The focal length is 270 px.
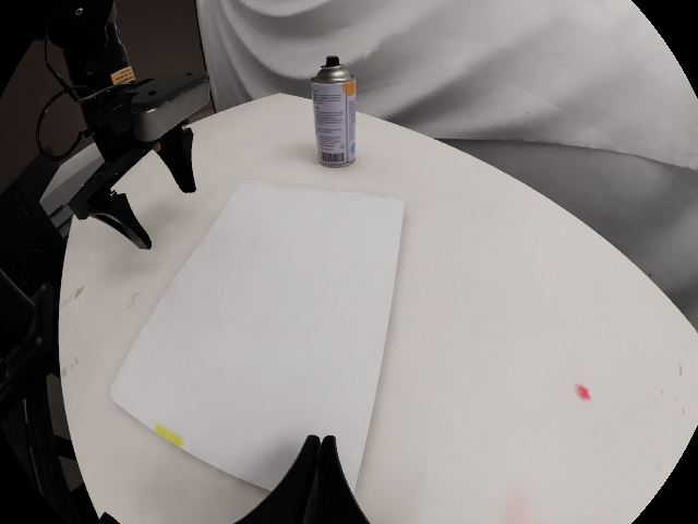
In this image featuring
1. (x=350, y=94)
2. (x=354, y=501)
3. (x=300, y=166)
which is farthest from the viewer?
(x=300, y=166)

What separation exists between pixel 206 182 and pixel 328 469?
41.7 cm

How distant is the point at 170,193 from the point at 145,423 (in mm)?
351

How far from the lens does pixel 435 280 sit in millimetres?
239

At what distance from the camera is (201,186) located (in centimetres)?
36.4

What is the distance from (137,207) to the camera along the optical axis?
13.40 inches

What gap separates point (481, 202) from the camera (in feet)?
1.057

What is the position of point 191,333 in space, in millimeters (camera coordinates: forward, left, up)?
(195, 135, -61)

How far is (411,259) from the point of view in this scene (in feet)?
0.840

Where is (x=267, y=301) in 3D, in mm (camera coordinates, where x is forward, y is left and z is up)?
(218, 69, -34)

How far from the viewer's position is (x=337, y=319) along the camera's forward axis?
207 mm

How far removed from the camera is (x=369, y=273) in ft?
0.778

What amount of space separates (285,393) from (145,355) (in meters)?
0.136

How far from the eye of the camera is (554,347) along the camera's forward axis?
0.183m

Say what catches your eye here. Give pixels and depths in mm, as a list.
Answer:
- spray can (333, 131): 330 mm
- white paper (316, 286): 228 mm

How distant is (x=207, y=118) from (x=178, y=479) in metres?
0.847

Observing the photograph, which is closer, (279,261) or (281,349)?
(281,349)

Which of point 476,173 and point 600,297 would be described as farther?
point 476,173
